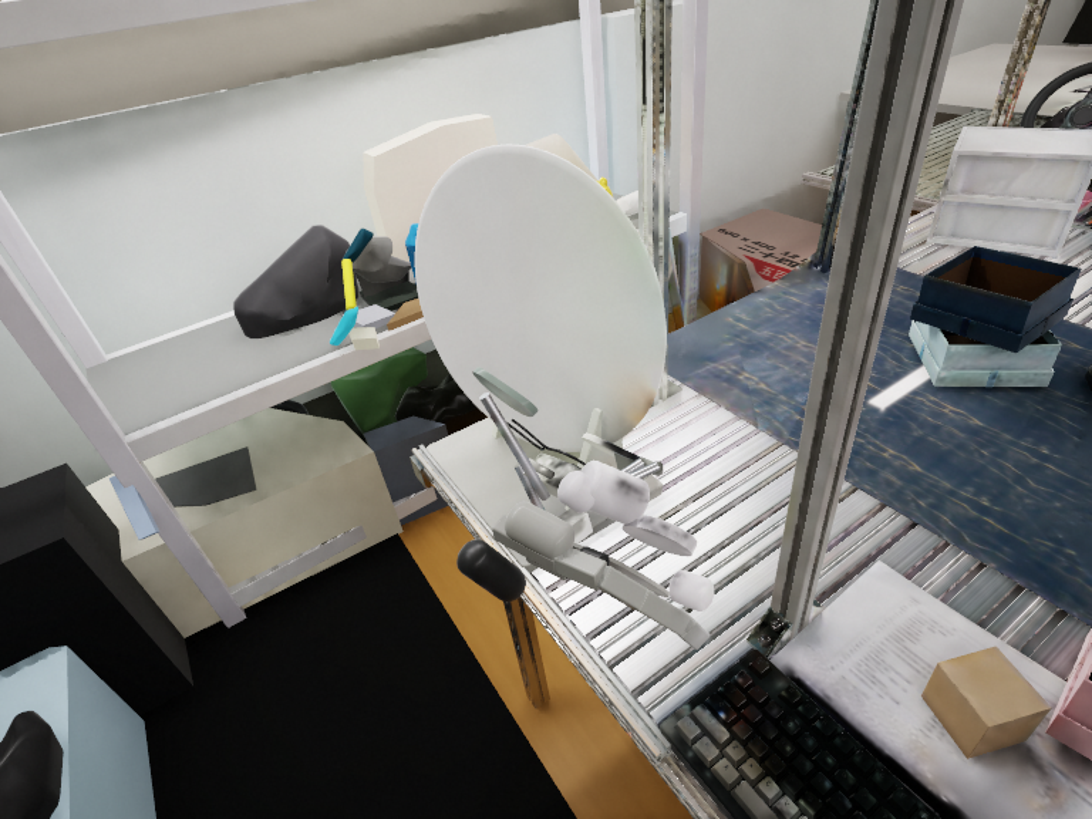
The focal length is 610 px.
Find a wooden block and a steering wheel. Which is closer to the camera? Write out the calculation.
Wooden block: at (1011, 710), depth: about 50.8 cm
Steering wheel: at (1054, 86), depth: about 162.9 cm
Depths: 50.8 < 162.9
Closer to the camera: wooden block
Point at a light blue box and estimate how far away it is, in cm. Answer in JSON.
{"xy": [1045, 377], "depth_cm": 90.4}
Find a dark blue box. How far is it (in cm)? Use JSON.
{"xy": [990, 293], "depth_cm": 85.5}
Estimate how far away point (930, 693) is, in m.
0.56
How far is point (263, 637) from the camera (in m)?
1.59
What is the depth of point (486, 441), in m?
0.94
